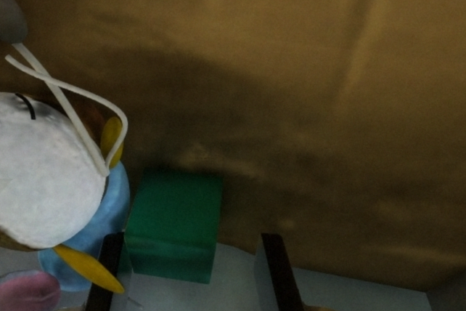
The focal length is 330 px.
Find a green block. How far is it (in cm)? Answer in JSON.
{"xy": [170, 200], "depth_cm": 11.1}
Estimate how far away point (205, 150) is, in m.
0.106
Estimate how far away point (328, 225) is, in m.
0.122
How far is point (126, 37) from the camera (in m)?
0.079
